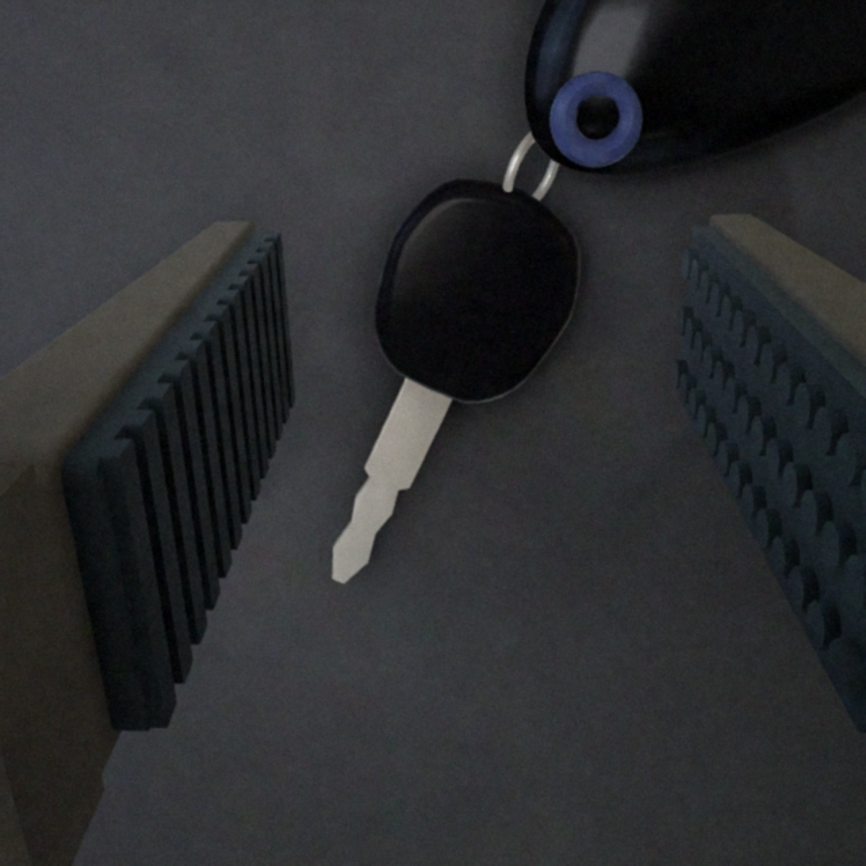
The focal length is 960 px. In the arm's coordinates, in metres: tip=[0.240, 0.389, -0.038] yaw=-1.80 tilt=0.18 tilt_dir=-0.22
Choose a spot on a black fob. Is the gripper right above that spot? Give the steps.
Black fob: pixel (740, 66)
Where the gripper would land: (476, 282)
Error right in the picture ≈ 0.033 m
Error up in the picture ≈ 0.027 m
Picture right, in the arm's axes = (cos(yaw), sin(yaw)) = (cos(-1.80), sin(-1.80)) = (-0.227, -0.974)
Picture up, in the arm's axes = (-sin(yaw), cos(yaw)) = (0.974, -0.227)
Move = error right × picture right + error up × picture up = 0.033 × (-0.227, -0.974) + 0.027 × (0.974, -0.227) = (0.019, -0.038) m
New position = tip + move = (0.240, 0.389) + (0.019, -0.038) = (0.259, 0.351) m
Distance to move = √(0.019² + (-0.038)²) = 0.042 m
Lined up (within 0.02 m)? 0.042 ≥ 0.02, so no
